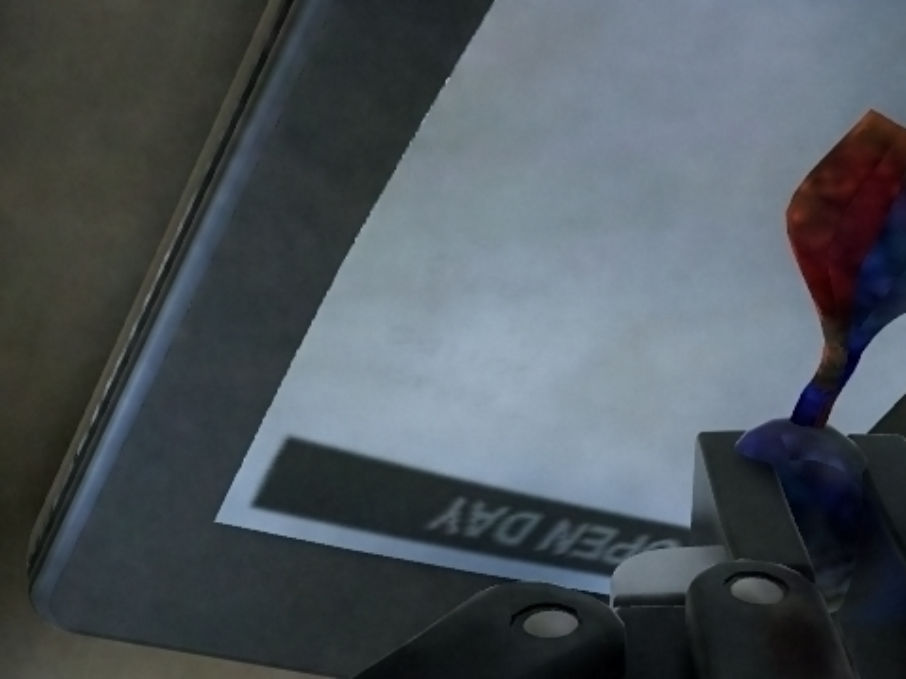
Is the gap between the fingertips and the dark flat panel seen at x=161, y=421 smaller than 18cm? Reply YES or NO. YES
